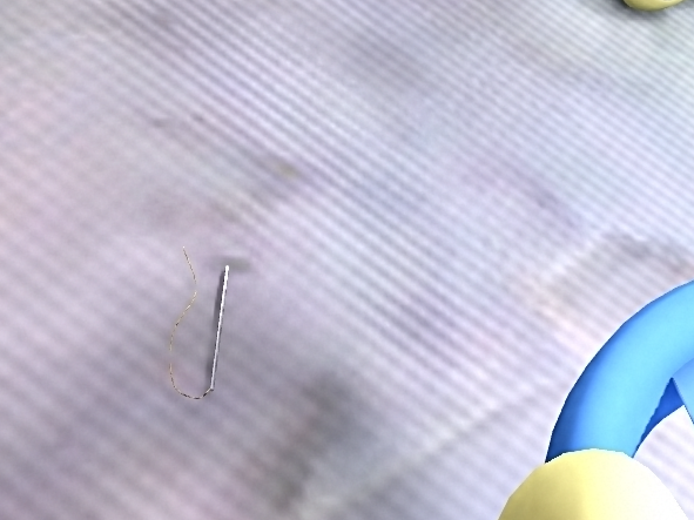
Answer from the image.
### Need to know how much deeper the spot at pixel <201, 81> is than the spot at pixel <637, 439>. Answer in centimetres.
Just about 21.0cm.

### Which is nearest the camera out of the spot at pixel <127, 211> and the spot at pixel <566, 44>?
The spot at pixel <127, 211> is nearer the lens.

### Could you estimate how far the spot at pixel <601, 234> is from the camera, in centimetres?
About 34.2cm from the camera.

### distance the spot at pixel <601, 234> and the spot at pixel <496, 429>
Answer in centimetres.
approx 9.4cm

